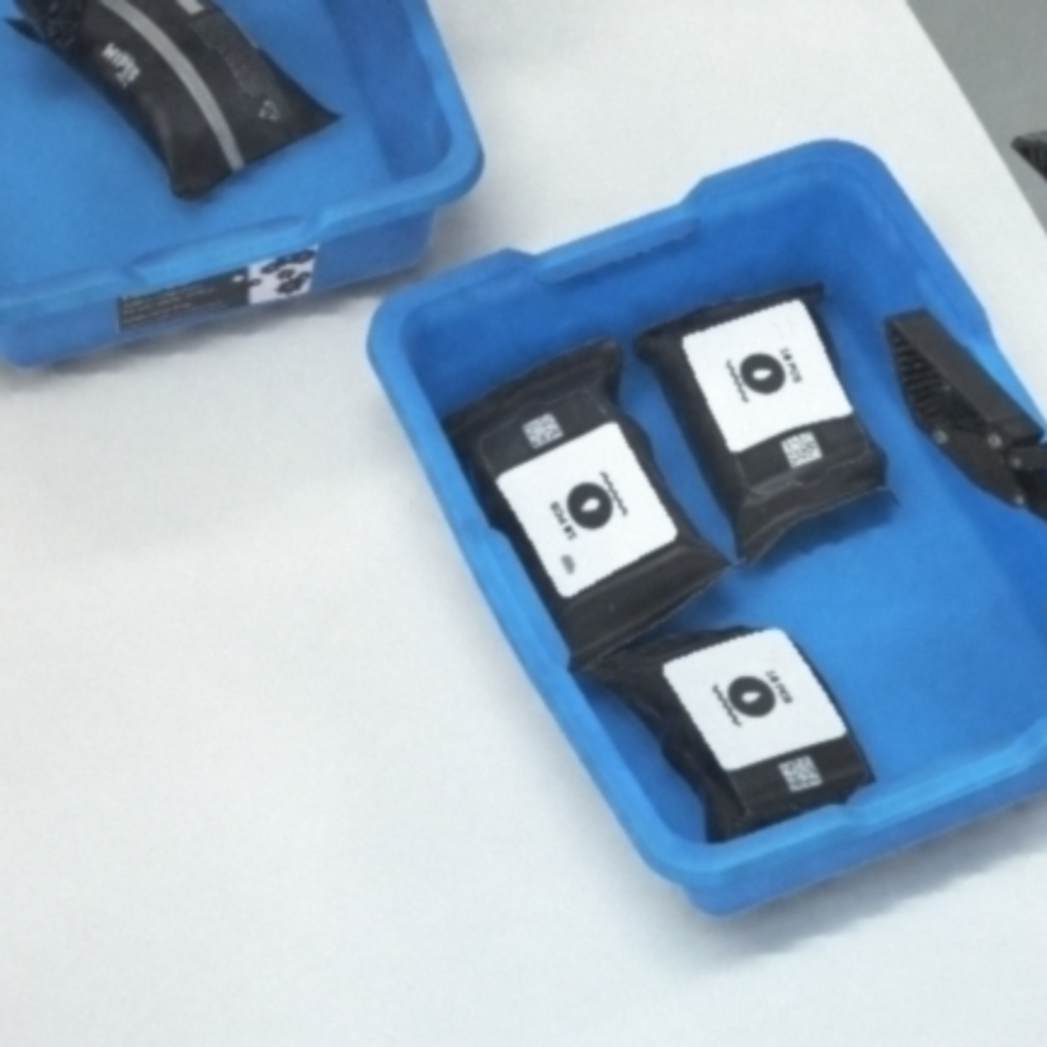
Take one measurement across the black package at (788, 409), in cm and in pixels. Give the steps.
True size ~ 7.1 cm
Endpoints: (688, 449), (846, 387)
Apparent size = sqrt((846 - 688)**2 + (449 - 387)**2) = 170 px
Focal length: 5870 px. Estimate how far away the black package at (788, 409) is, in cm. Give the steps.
Distance = focal length * true size / apparent size = 5870 * 7.1 / 170 = 245.2 cm
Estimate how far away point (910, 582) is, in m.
2.43
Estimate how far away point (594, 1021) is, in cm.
230.2
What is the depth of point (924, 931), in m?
2.33
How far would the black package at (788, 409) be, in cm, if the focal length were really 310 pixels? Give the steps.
Distance = focal length * true size / apparent size = 310 * 7.1 / 170 = 12.9 cm
